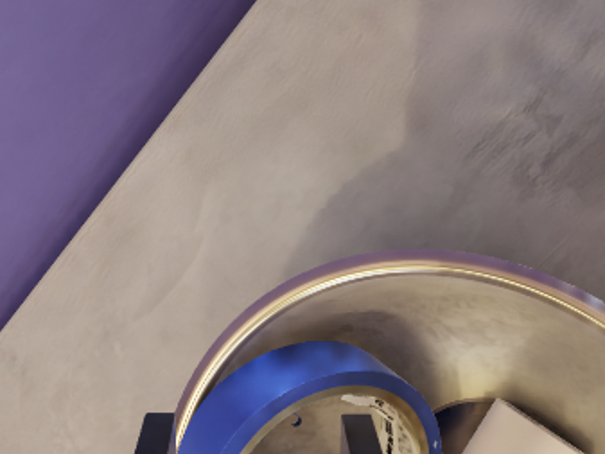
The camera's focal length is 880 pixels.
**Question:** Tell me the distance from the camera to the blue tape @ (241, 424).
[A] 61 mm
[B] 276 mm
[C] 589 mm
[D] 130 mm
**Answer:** [B]

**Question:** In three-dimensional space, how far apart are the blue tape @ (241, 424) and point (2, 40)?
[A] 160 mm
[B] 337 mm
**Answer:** [A]

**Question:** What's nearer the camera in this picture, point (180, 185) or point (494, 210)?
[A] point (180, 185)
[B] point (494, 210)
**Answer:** [B]

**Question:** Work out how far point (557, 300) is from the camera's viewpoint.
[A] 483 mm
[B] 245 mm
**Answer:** [B]

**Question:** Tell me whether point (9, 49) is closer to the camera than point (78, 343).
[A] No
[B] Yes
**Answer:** [B]

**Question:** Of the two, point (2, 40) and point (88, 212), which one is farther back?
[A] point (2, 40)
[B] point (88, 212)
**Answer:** [B]

